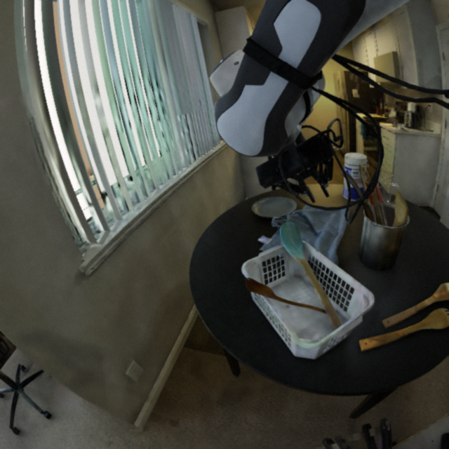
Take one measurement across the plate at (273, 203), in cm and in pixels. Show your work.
True size ≈ 19.8 cm
Opposite edges: (252, 207), (296, 207)
Apparent size = 296 - 252 = 44 px
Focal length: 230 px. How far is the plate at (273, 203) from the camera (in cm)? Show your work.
Depth = focal length · true size / apparent size = 230 · 19.8 / 44 = 103.5 cm
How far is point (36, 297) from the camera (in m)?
0.48
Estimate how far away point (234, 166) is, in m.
2.31
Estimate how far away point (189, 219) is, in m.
1.41
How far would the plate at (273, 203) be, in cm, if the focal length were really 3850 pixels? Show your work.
Depth = focal length · true size / apparent size = 3850 · 19.8 / 44 = 1732.5 cm
